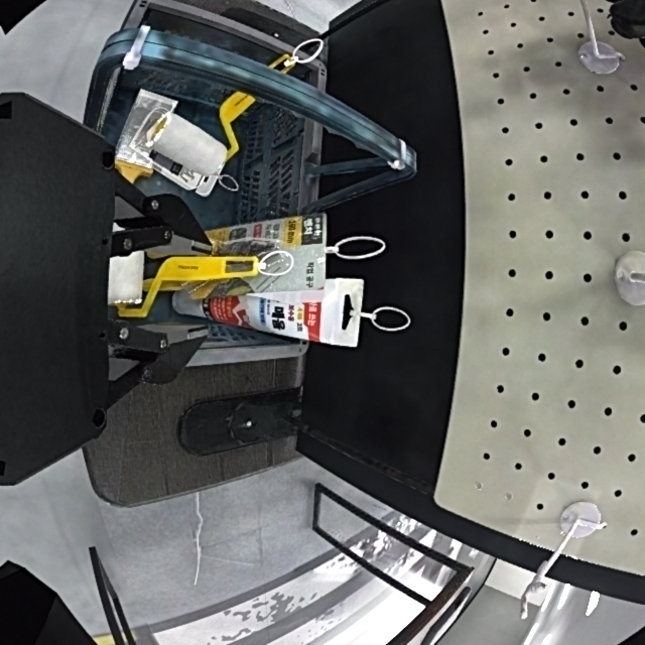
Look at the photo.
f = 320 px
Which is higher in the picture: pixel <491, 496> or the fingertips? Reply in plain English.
In the picture, the fingertips appear higher than pixel <491, 496>.
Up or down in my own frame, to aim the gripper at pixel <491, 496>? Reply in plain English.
In the end effector's frame, the vertical direction toward pixel <491, 496> is down.
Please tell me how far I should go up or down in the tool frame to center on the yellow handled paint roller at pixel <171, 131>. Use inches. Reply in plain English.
The gripper's vertical error to the yellow handled paint roller at pixel <171, 131>, expressed in its own frame, is 6.1 inches up.
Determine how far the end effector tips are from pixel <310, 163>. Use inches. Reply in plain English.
From the fingertips, the distance to pixel <310, 163> comes to 7.0 inches.
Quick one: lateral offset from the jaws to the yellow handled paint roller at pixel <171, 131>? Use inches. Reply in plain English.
The left/right displacement of the yellow handled paint roller at pixel <171, 131> relative to the tool tip is 3.2 inches left.
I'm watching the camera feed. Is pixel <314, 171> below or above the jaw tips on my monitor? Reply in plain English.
In the picture, pixel <314, 171> is above the jaw tips.
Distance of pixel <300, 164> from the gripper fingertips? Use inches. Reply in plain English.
Right now, pixel <300, 164> is 7.3 inches from the gripper tips.
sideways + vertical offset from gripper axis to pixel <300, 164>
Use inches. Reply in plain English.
The sideways and vertical offset from the gripper's axis to pixel <300, 164> is 1.4 inches right and 4.8 inches up.
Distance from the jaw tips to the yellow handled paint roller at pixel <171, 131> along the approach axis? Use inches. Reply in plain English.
Only counting the approach direction, the yellow handled paint roller at pixel <171, 131> is forward of the fingertip plane by 3.4 inches.
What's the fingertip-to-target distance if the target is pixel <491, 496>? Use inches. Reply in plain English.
The gap from the gripper tips to pixel <491, 496> is around 10.7 inches.
